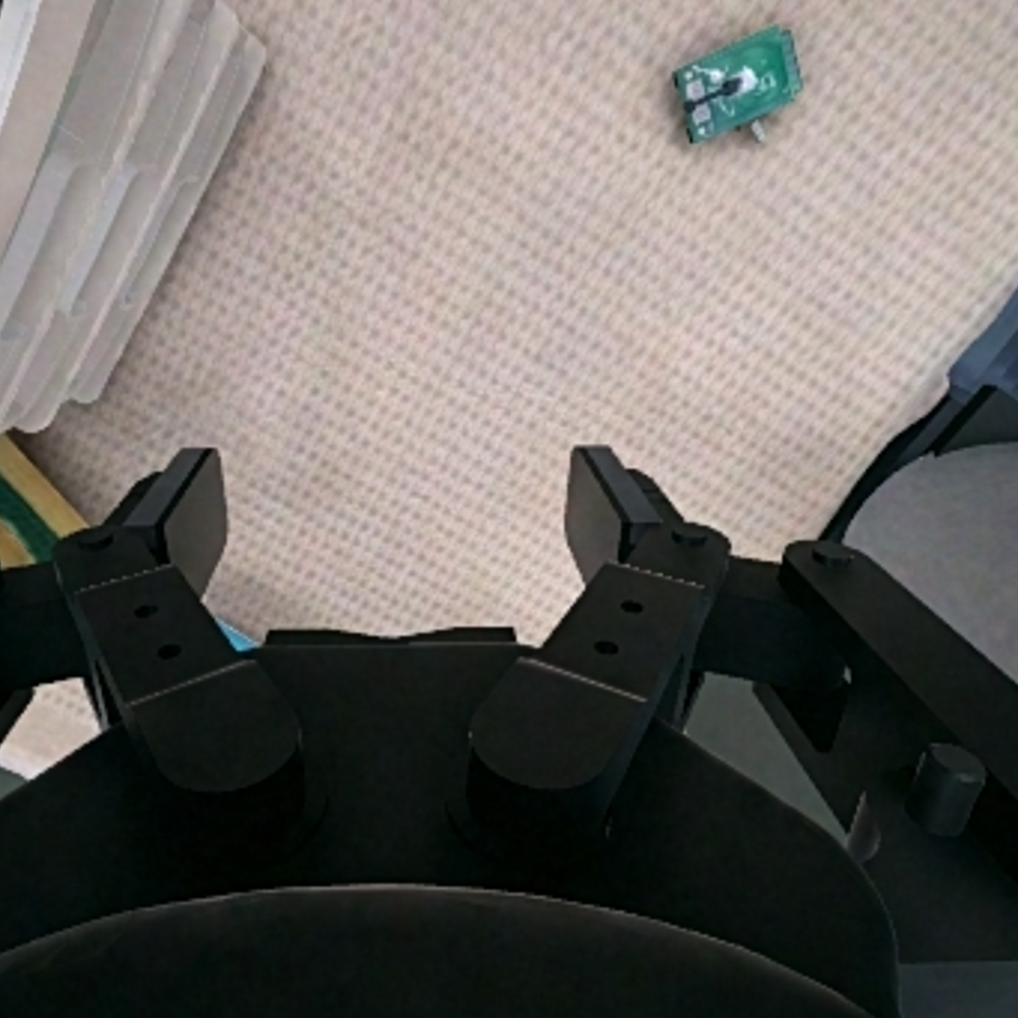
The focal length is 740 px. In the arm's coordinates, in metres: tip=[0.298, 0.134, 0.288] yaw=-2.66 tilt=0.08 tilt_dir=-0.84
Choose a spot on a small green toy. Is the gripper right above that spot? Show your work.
Small green toy: pixel (759, 67)
Going straight down, the gripper lands at: (411, 320)
Gap right in the image ≈ 0.160 m
Gap up in the image ≈ 0.115 m
Image right, in the arm's axes = (cos(yaw), sin(yaw)) = (cos(-2.66), sin(-2.66)) = (-0.886, -0.463)
Image up, in the arm's axes = (-sin(yaw), cos(yaw)) = (0.463, -0.886)
Move = gap right × image right + gap up × image up = 0.160 × (-0.886, -0.463) + 0.115 × (0.463, -0.886) = (-0.089, -0.176) m
Goal = tip + move = (0.298, 0.134) + (-0.089, -0.176) = (0.209, -0.042) m
Length of the move = √((-0.089)² + (-0.176)²) = 0.197 m
Lined up (within 0.02 m)? 0.197 ≥ 0.02, so no
